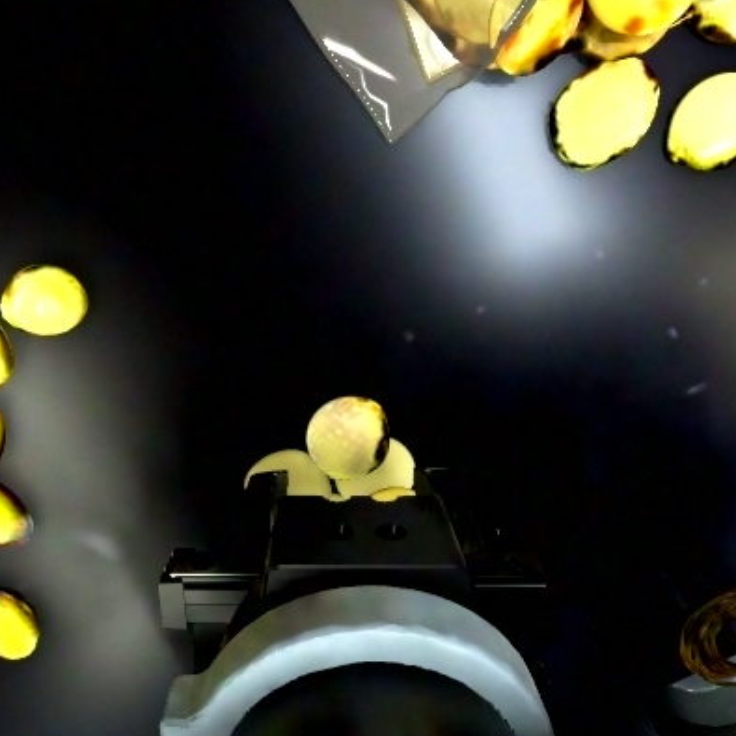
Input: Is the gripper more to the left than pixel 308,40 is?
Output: no
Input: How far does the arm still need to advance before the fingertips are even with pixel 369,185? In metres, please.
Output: Roughly 0.031m ahead of the tips.
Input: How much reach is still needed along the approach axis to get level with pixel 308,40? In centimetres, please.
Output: It's 2.9cm.
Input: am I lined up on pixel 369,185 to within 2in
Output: no
